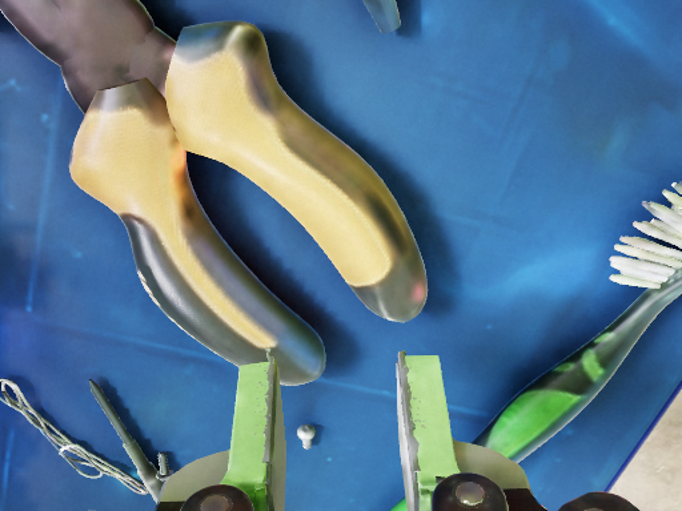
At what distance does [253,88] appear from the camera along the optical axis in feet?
0.545

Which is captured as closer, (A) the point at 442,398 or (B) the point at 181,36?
(A) the point at 442,398

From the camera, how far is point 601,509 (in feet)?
0.362

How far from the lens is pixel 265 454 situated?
0.414 ft

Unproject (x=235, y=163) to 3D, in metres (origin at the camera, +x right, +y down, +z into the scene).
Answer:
(-0.026, -0.022, 0.175)

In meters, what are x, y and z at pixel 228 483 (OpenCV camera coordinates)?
(-0.019, 0.038, 0.121)

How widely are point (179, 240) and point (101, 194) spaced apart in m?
0.021

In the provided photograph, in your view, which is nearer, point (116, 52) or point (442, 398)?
point (442, 398)

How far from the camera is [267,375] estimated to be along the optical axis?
0.151 meters

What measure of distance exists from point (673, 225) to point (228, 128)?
0.394 feet

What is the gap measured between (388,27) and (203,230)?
2.67 inches

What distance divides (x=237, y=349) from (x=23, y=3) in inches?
3.91

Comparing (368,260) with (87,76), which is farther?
(368,260)

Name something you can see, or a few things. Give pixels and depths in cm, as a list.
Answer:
- slender pointed rod (136, 455): 23.0 cm

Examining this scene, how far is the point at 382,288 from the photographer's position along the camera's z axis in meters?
0.192

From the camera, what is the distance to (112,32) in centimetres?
16.1

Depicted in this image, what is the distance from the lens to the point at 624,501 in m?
0.112

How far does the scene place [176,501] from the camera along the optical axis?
123mm
